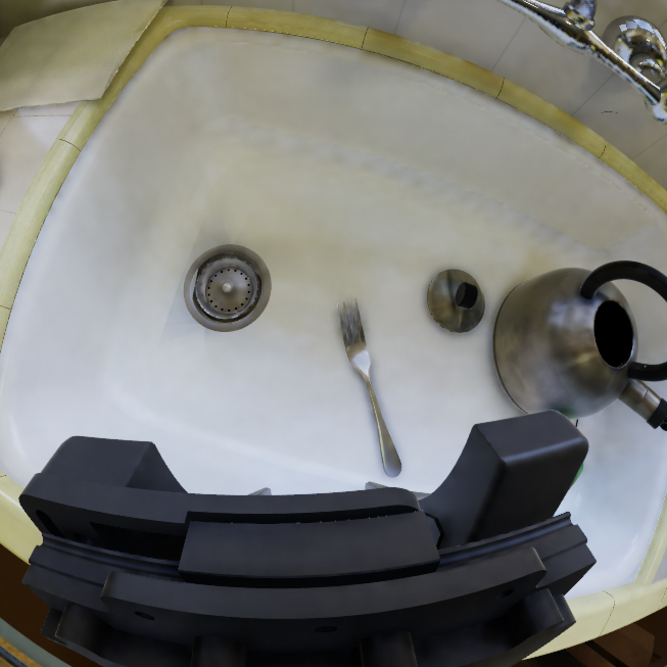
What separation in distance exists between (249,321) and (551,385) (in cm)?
33.8

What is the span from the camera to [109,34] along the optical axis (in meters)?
0.208

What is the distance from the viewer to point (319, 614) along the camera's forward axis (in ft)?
0.082

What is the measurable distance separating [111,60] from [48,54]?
12.3cm

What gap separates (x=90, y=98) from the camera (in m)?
0.208

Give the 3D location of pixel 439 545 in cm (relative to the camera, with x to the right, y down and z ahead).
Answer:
(2.4, 4.8, 6.5)

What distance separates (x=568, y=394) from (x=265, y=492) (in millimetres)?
323

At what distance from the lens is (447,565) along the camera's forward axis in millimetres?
36

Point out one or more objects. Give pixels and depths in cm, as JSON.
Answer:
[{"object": "strainer basket", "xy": [232, 280], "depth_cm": 39.7}, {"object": "silver fork", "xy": [389, 465], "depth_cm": 36.9}, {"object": "metal pot lid", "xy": [462, 313], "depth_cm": 39.0}, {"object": "flat rectangular sheet", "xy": [60, 45], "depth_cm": 20.1}, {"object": "metal kettle", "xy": [578, 346], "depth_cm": 28.5}]

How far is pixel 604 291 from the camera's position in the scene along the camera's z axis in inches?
11.47

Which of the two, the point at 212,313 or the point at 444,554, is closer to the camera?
the point at 444,554

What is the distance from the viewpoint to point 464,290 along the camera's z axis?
36.6cm

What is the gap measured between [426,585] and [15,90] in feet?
1.649

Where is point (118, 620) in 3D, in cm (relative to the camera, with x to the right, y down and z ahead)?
(-2.7, 3.7, 2.7)

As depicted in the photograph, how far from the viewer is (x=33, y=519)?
3.4cm

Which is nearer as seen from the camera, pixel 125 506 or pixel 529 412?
pixel 125 506

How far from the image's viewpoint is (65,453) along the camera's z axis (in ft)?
0.140

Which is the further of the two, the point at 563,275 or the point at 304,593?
the point at 563,275
